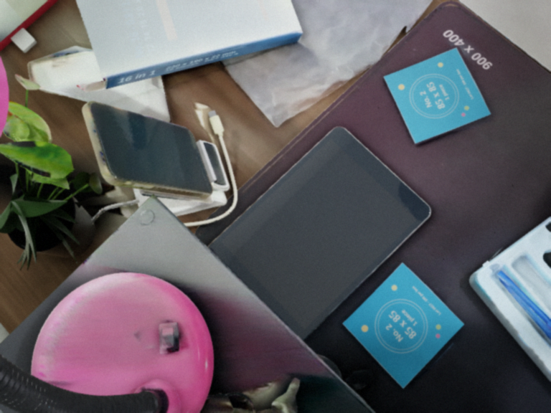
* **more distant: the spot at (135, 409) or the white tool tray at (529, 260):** white tool tray at (529, 260)
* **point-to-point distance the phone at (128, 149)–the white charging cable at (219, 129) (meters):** 0.148
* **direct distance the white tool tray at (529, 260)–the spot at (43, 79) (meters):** 0.547
